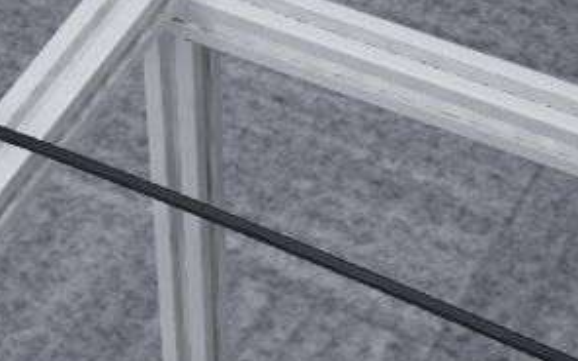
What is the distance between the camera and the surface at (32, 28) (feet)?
5.5 feet.
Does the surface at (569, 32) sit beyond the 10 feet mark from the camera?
No.
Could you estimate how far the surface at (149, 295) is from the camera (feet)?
5.0 feet.
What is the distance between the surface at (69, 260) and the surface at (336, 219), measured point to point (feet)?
0.6 feet.
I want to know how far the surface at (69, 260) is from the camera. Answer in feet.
5.0 feet.
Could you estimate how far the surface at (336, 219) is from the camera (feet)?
5.1 feet.
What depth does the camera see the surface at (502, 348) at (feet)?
4.9 feet.
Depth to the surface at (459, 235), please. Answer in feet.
5.1 feet.
